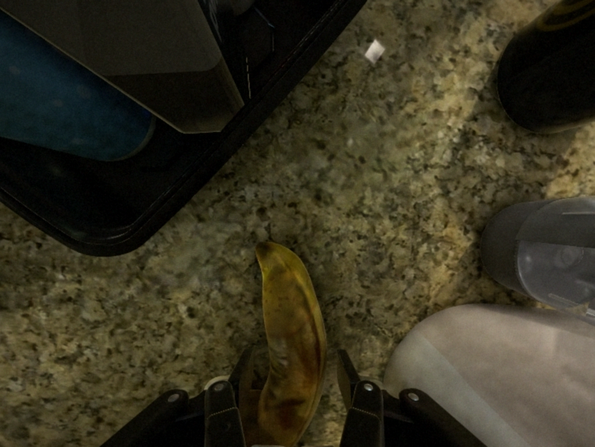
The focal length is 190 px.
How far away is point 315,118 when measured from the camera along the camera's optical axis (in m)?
0.141

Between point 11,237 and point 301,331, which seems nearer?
point 301,331

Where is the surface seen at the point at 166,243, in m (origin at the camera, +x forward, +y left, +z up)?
(0.143, 0.098, -0.015)

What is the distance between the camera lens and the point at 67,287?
14.3cm

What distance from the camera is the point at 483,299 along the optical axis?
0.518 ft

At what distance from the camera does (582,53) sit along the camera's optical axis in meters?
0.103

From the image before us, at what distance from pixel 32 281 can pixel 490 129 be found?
36.4cm

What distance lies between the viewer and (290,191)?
14.4 cm

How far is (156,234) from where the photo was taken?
142 mm

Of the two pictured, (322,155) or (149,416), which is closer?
(149,416)

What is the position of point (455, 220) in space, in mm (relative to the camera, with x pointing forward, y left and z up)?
(152, -126, 2)

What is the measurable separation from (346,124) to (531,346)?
0.175 metres

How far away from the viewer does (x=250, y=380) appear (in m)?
0.126

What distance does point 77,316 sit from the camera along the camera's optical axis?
0.145 metres

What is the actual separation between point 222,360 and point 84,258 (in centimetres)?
13.0

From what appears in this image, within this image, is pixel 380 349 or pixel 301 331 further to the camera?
pixel 380 349

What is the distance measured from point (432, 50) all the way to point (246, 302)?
235 mm

